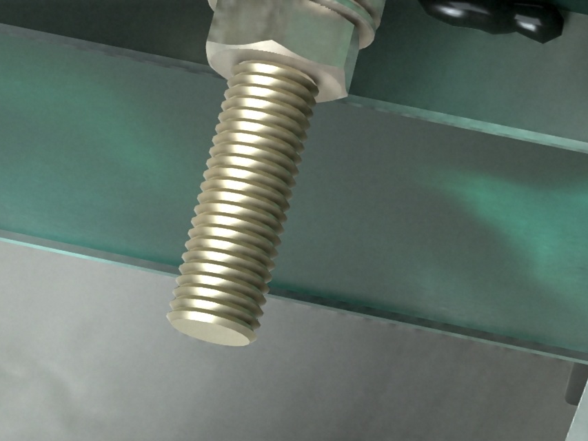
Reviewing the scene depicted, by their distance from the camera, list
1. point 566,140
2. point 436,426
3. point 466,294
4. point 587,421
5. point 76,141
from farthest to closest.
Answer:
point 436,426 > point 466,294 > point 76,141 > point 587,421 > point 566,140

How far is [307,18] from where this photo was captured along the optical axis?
0.597m

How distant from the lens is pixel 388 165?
116.2 centimetres

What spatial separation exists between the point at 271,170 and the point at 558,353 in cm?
78.2

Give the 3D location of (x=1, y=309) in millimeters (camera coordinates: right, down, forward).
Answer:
(-155, 47, 1504)

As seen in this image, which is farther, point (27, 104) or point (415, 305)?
point (415, 305)

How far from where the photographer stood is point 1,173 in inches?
51.03

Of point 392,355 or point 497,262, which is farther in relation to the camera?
point 392,355

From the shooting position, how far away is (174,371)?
4.894 feet

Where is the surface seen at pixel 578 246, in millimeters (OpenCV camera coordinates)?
(121, 11, 1208)

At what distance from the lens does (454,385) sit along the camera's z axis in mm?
1486

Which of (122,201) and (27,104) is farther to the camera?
(122,201)

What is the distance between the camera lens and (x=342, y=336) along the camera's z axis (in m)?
1.495

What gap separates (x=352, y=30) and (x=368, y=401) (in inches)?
35.19

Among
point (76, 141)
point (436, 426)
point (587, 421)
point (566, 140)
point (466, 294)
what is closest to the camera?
point (566, 140)

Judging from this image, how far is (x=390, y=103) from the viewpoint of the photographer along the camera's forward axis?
3.136 feet

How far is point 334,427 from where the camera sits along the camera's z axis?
148.1 cm

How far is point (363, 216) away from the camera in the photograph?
1235 mm

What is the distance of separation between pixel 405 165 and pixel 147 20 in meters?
0.218

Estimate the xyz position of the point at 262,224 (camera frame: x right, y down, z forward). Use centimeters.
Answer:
(-0.7, 0.1, 59.2)

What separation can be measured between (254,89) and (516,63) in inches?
14.61

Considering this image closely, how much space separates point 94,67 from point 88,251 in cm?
26.6

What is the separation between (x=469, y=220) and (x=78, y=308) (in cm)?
35.4
